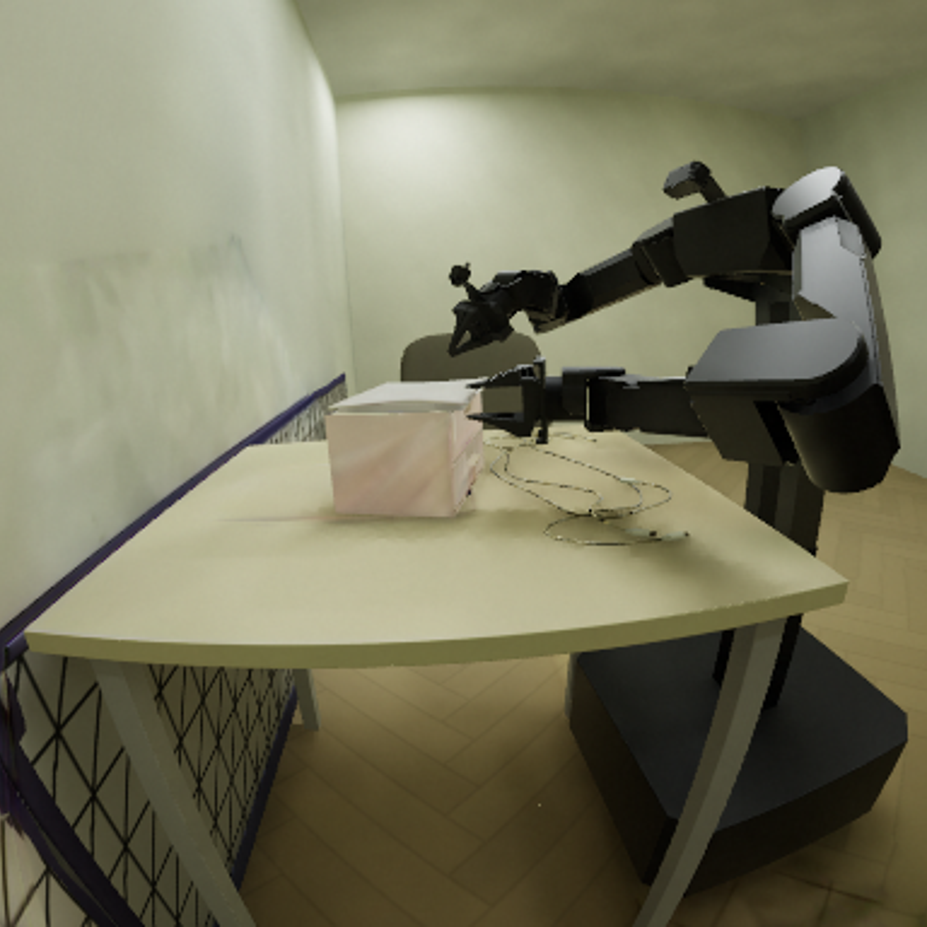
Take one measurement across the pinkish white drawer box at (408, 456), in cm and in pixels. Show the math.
Physical span ≈ 13.2 cm
Edges: (403, 412), (415, 516)
Span in pixels = √((415 - 403)² + (516 - 412)²) = 105 px
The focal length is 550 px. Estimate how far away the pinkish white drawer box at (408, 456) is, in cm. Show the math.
Depth = focal length · physical span / span in pixels = 550 · 13.2 / 105 = 69.1 cm
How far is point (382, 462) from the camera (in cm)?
68.7
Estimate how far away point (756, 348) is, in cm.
37.9
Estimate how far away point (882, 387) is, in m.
0.271
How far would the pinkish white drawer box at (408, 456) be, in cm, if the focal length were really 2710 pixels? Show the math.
Depth = focal length · physical span / span in pixels = 2710 · 13.2 / 105 = 340.7 cm
